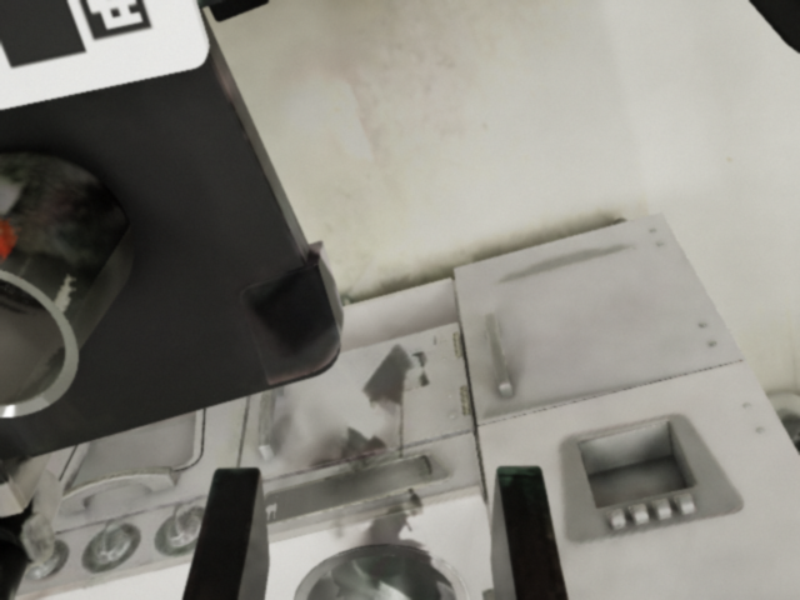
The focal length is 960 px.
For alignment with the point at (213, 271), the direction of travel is left.
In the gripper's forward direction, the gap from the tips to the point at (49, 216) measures 14.6 centimeters.
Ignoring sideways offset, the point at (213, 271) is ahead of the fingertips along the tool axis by 18.3 centimeters.
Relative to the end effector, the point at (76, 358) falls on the left.
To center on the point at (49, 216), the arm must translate left.
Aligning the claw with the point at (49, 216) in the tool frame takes 10.3 centimeters to the left and 1.8 centimeters down.
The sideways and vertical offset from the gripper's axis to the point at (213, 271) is 6.4 centimeters to the left and 5.7 centimeters down.
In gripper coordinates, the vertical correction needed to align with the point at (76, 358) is 4.8 centimeters down.
